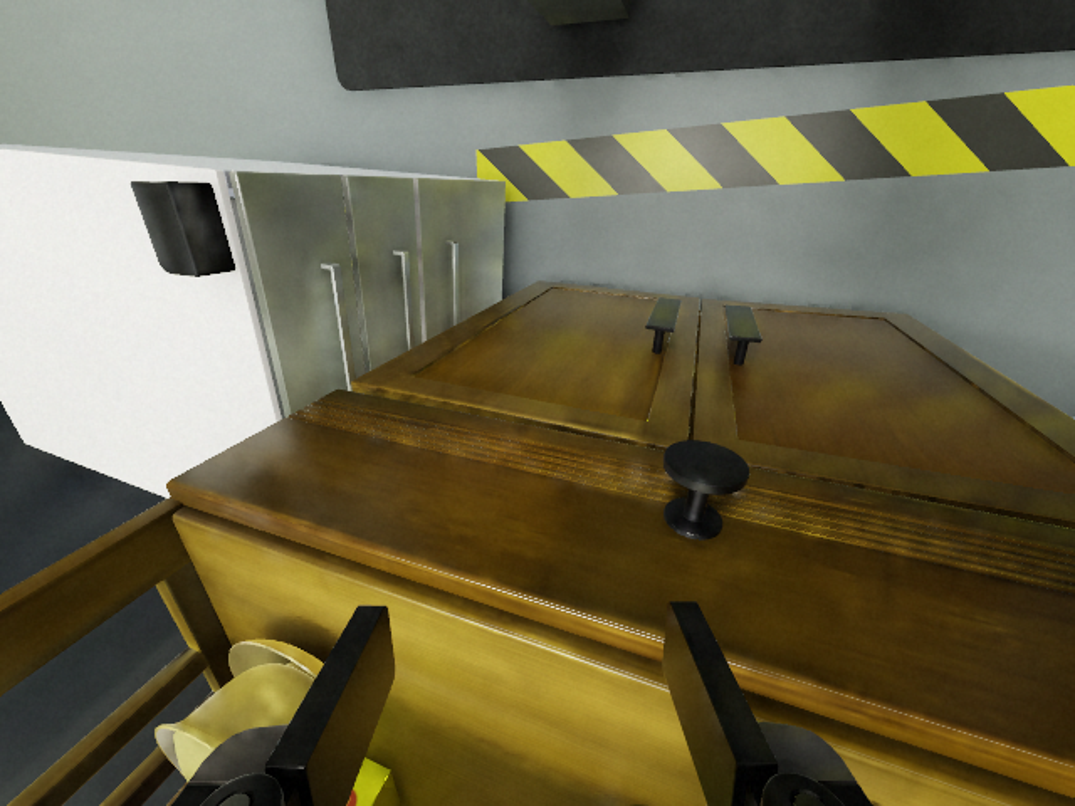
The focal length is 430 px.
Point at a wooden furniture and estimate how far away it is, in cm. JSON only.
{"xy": [613, 538], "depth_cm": 23.9}
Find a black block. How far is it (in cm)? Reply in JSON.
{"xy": [197, 222], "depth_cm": 35.1}
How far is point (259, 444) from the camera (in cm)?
31.8
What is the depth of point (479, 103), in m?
0.830
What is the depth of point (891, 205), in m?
0.691
